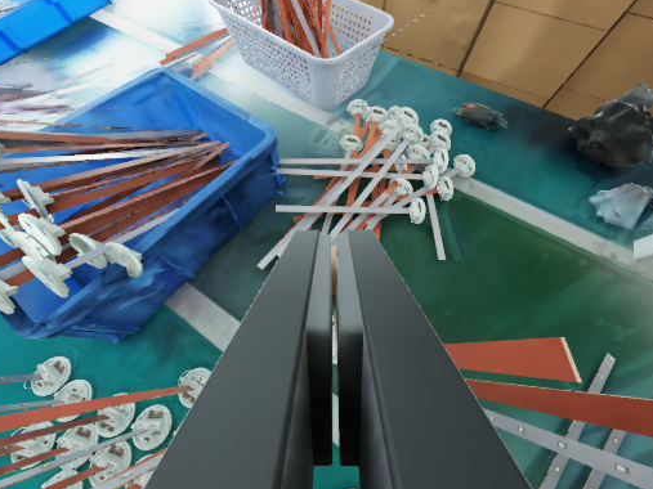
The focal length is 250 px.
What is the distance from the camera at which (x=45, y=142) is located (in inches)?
12.33

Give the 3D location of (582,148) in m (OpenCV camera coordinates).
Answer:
(0.486, -0.183, 0.442)

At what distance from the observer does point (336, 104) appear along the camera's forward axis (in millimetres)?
523

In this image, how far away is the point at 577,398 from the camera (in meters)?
0.097

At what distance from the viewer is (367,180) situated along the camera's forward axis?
17.55 inches

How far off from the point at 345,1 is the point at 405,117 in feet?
1.061

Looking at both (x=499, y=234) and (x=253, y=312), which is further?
(x=499, y=234)

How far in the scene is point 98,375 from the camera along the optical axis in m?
0.326

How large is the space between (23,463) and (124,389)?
0.083 metres

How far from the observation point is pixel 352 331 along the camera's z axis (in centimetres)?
3.1

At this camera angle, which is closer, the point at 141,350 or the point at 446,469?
the point at 446,469

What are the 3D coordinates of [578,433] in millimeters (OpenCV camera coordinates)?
(291, 214, 286)

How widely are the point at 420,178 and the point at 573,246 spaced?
0.886 feet

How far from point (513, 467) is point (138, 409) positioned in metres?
0.417

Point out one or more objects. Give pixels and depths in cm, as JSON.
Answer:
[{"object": "white perforated basket", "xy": [286, 32], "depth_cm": 47.9}]

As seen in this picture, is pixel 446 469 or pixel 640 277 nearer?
pixel 446 469

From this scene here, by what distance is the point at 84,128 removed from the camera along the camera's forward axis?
14.25 inches

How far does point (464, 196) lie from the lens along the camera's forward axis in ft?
1.413
